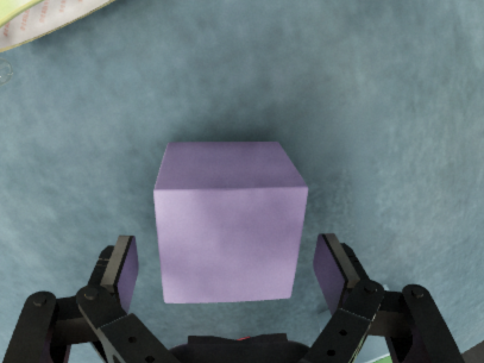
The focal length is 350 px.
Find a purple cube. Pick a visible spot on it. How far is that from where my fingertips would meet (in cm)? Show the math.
Where the fingertips would meet: pixel (226, 245), depth ≈ 16.2 cm
Purple cube: pixel (227, 196), depth ≈ 15.1 cm
Ahead = object depth − fingertip depth = 15.1 − 16.2 = -1.1 cm
Right of the fingertips ≈ 0.0 cm
Down from the fingertips ≈ -2.5 cm
Distance = √(ahead² + right² + down²) = √((-1.1)² + 0.0² + (-2.5)²) = 2.7 cm
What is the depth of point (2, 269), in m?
0.26
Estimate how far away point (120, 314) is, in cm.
10.2
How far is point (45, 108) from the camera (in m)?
0.21
